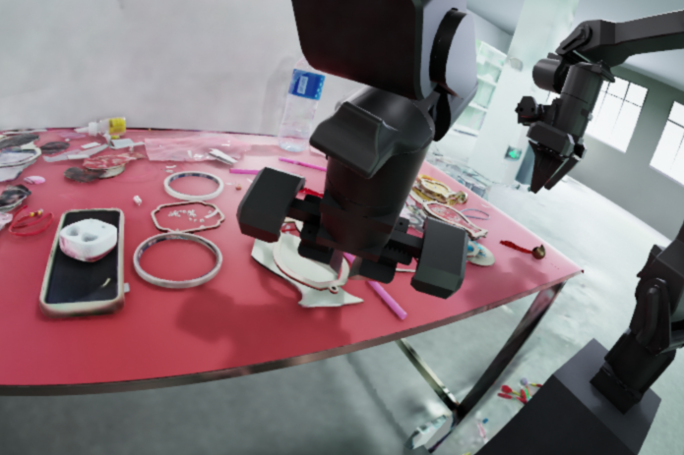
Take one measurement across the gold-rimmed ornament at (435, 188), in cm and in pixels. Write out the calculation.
Physical size ≈ 8.2 cm
Opposite edges: (419, 181), (454, 197)
Size in the image = √((454 − 419)² + (197 − 181)²) = 38 px
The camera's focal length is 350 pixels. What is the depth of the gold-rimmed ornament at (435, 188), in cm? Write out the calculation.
Distance from the camera = focal length × physical size ÷ size in the image = 350 × 8.2 ÷ 38 = 75.5 cm
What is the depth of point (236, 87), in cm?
66.2
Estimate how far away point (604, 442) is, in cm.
25.0
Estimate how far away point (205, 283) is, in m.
0.300
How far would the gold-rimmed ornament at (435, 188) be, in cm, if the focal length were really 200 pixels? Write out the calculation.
Distance from the camera = focal length × physical size ÷ size in the image = 200 × 8.2 ÷ 38 = 43.2 cm
